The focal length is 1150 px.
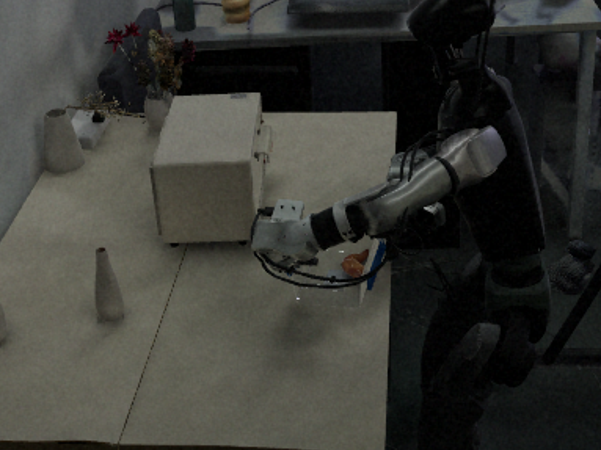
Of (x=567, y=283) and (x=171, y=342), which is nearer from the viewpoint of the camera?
(x=171, y=342)

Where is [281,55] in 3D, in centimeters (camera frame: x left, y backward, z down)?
(5.5, -336.4, -49.9)

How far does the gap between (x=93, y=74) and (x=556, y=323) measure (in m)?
1.446

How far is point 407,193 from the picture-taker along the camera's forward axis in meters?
1.732

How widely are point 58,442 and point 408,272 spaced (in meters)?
1.931

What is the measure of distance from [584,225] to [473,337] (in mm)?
1750

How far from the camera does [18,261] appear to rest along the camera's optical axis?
2.156 meters

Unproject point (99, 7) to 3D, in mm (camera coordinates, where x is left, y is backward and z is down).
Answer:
(512, -2897, -555)

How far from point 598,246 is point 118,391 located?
215.0 centimetres

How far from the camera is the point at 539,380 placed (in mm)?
3018

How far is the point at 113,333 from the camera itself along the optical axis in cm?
193.5

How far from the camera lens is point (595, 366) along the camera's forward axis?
2859 millimetres

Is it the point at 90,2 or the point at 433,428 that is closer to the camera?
the point at 433,428

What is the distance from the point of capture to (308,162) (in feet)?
8.029

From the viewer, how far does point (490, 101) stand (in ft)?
6.141

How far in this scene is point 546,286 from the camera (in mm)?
2047

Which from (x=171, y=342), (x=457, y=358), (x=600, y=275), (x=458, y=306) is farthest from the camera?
(x=600, y=275)
